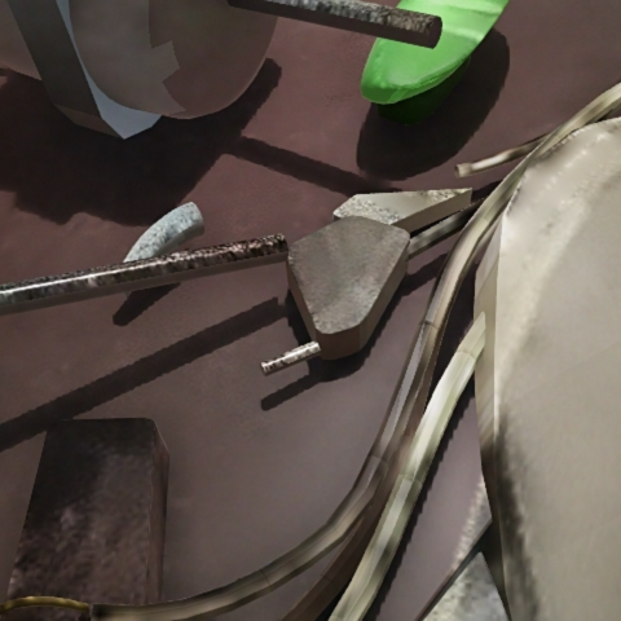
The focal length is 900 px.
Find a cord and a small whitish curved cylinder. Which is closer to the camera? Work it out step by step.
Cord: pixel (435, 410), depth ≈ 21.1 cm
Small whitish curved cylinder: pixel (171, 228), depth ≈ 24.9 cm
Comparison: 21.1 < 24.9
Closer to the camera: cord
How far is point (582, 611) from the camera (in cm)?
19.3
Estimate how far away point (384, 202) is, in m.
0.26
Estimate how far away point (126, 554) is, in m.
0.20
